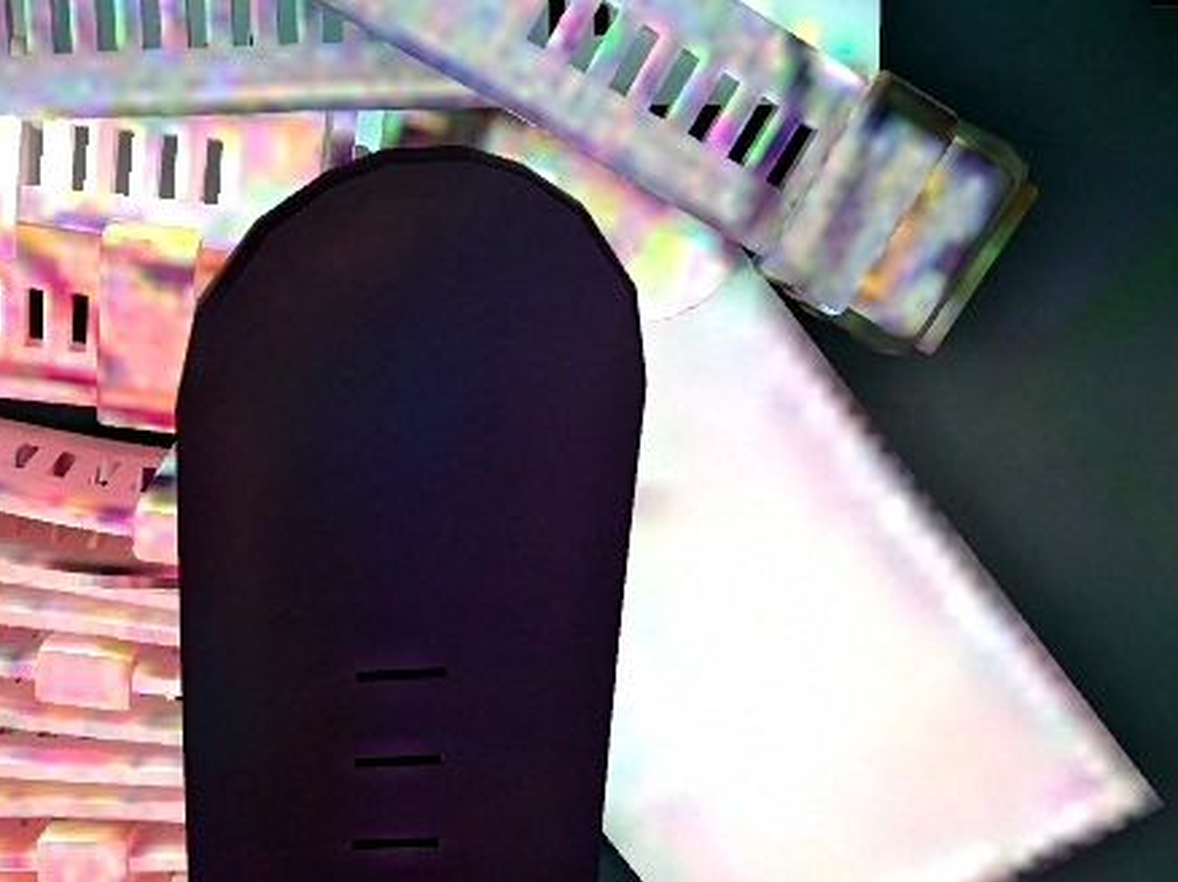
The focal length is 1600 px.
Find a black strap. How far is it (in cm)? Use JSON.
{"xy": [412, 302], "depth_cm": 6.4}
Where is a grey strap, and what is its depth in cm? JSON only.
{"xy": [905, 178], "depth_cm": 16.6}
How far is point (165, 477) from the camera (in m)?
0.175
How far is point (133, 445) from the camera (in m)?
0.188
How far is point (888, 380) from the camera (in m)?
0.183
